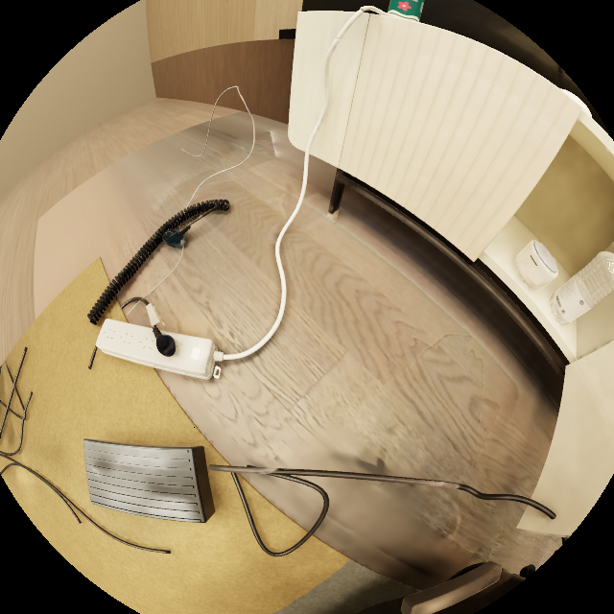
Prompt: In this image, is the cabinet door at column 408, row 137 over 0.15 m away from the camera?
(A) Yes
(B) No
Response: A

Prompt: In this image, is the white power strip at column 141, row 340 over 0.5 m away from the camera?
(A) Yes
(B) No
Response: B

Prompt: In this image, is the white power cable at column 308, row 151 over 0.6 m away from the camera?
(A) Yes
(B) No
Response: B

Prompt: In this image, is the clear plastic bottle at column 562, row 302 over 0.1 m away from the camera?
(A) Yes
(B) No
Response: A

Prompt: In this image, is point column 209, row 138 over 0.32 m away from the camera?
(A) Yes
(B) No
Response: A

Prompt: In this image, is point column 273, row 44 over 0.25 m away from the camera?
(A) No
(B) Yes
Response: B

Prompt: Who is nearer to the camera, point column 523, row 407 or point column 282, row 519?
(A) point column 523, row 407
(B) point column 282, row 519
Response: B

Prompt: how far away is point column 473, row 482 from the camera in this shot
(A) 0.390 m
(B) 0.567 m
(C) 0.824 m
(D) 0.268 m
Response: D

